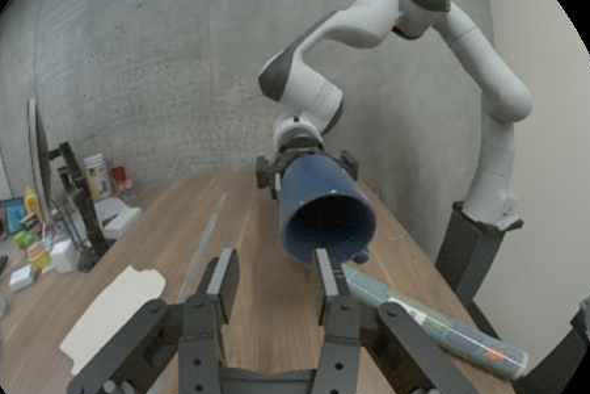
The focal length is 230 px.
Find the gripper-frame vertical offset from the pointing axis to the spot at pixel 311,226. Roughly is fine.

Down by 2 in

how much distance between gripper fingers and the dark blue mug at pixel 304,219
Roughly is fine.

Approximately 6 in

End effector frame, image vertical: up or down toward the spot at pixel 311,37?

Up

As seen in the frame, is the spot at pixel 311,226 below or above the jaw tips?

Above

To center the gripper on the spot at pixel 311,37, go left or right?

Right

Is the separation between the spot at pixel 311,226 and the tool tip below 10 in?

Yes

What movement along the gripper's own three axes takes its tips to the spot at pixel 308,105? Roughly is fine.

Right by 2 in, up by 3 in and forward by 14 in

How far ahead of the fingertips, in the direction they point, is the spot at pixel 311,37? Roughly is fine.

Approximately 15 in

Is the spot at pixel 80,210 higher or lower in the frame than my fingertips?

Higher

